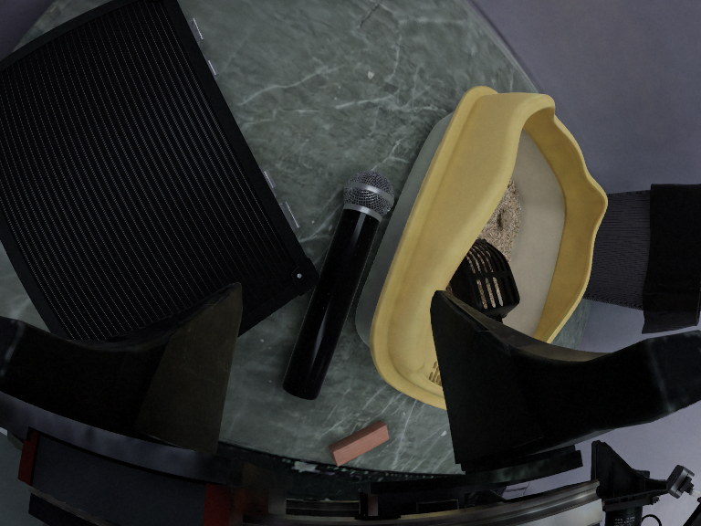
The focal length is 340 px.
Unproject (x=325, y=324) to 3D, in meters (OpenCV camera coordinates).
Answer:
(-0.023, 0.056, 0.306)

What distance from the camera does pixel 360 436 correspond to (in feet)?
1.21

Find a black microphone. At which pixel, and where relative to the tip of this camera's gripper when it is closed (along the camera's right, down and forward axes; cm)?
[363,201], offset (1.9, -6.7, 16.9)

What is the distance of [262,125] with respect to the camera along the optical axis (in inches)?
11.90

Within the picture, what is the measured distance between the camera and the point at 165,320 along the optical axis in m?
0.10

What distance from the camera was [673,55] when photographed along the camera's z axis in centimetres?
30.3

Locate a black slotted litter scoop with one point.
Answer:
(463,281)

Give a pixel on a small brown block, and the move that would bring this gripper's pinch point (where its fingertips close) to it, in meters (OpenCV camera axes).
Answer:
(356, 442), offset (0.013, 0.200, 0.217)

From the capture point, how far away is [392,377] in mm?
295

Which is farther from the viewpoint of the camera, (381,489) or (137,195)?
(137,195)

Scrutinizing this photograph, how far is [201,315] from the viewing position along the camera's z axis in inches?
4.11

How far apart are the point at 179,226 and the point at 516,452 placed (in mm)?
231

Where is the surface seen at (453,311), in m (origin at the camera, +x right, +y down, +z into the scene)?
(0.038, 0.018, 0.123)

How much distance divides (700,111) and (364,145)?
0.65 metres

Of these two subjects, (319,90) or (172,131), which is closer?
(172,131)

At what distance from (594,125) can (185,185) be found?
767 millimetres

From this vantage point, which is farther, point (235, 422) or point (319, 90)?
point (319, 90)

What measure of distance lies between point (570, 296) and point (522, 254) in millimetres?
119

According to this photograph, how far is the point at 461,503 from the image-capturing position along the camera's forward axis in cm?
6.4

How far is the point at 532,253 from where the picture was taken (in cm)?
47.2
